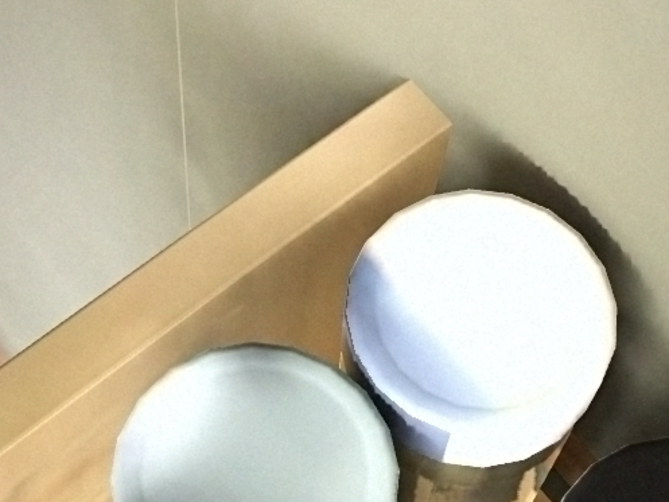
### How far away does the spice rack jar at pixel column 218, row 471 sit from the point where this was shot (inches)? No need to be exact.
8 inches

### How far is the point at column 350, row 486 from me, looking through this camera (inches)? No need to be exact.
8 inches

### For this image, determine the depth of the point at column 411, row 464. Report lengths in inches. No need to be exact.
9 inches

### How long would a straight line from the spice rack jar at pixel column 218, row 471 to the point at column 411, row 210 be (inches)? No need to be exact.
2 inches

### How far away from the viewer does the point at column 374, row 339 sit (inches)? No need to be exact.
9 inches

